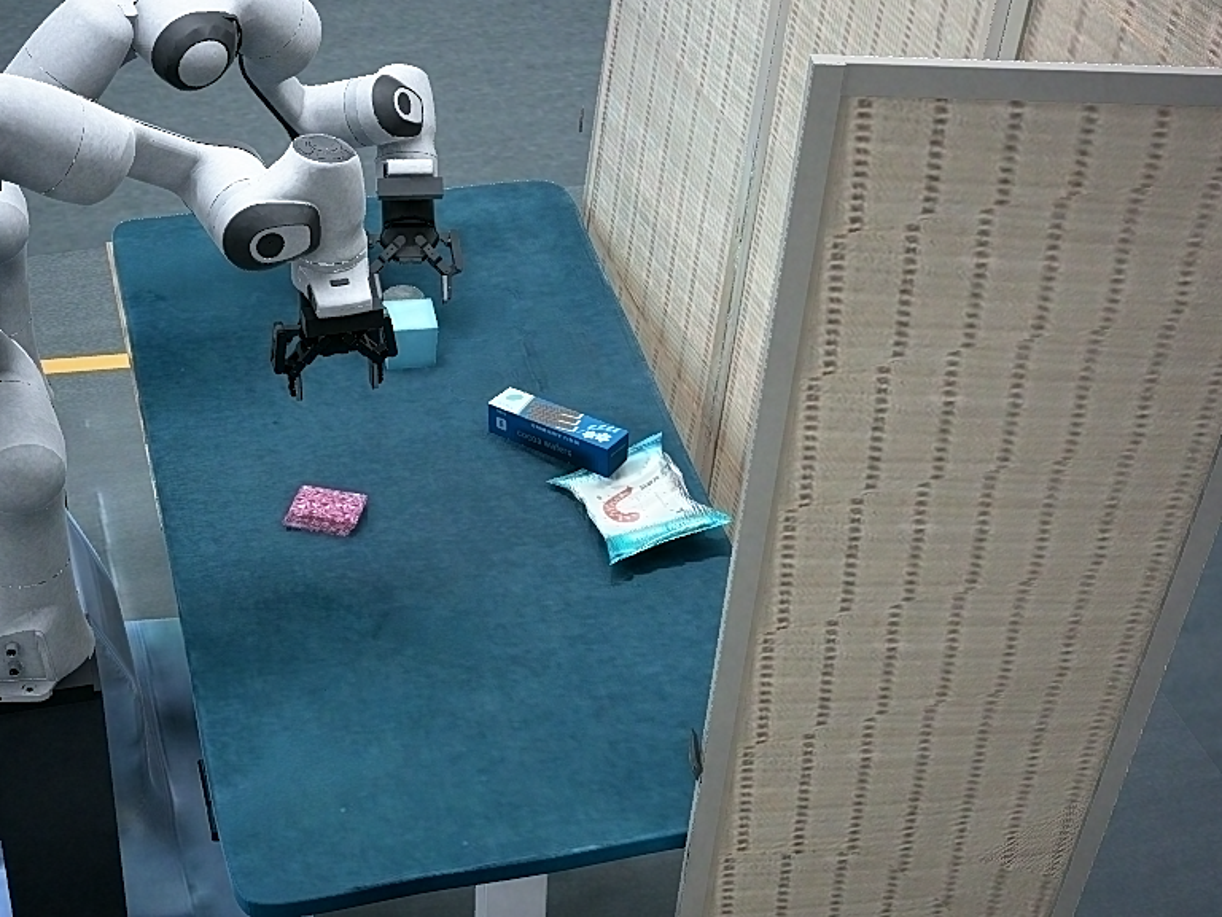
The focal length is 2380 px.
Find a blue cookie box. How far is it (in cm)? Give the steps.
Pixel: (599, 438)
Edge pixels: (549, 455), (566, 409)
Apparent size = sqrt((566 - 549)^2 + (455 - 409)^2) = 49 px
Real size: about 6.6 cm
Depth = focal length * real size / apparent size = 2380 * 6.6 / 49 = 320.6 cm
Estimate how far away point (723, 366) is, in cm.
340.7
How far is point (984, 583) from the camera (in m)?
2.474
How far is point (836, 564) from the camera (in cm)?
243.7
